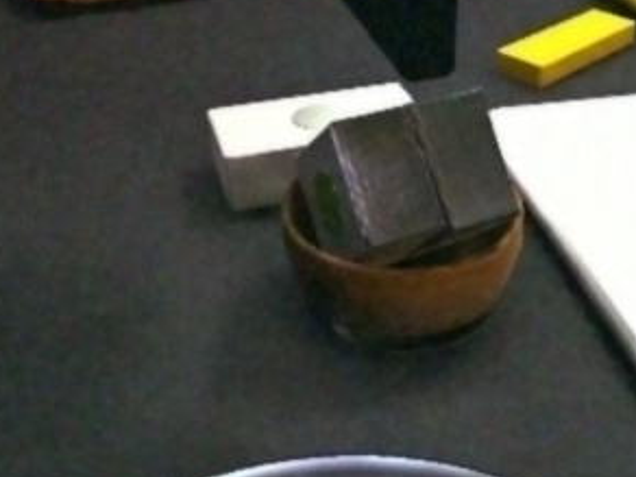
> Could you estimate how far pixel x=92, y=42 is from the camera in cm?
41.2 centimeters
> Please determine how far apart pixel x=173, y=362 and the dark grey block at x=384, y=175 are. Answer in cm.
7.5 centimeters
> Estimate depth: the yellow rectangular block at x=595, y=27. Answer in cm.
38.3 centimeters
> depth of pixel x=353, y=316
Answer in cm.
22.0 centimeters
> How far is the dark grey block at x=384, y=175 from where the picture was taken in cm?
20.6 centimeters
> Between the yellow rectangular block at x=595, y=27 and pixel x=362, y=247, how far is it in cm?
23.4 centimeters
